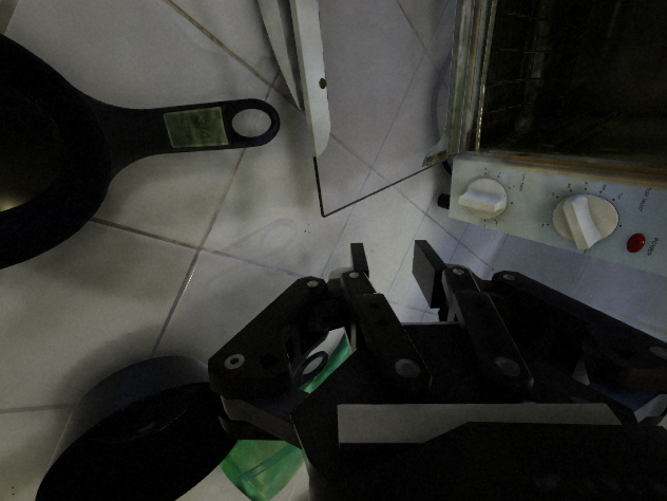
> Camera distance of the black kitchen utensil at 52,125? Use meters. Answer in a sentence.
The distance between the lens and the black kitchen utensil at 52,125 is 0.128 metres.
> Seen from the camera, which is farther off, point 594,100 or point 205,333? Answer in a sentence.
Between point 594,100 and point 205,333, the one lying at greater depth is point 594,100.
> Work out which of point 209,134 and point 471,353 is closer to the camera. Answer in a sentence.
From the camera's viewpoint, the closer of point 209,134 and point 471,353 is point 471,353.
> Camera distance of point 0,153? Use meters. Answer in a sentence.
From the lens, point 0,153 is about 0.121 metres away.
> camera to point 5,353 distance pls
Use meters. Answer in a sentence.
The camera is separated from point 5,353 by 0.145 metres.
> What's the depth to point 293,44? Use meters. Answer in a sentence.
The camera depth at point 293,44 is 0.161 metres.
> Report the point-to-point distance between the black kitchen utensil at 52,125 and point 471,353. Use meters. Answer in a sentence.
The segment joining the black kitchen utensil at 52,125 and point 471,353 has a length of 0.187 metres.
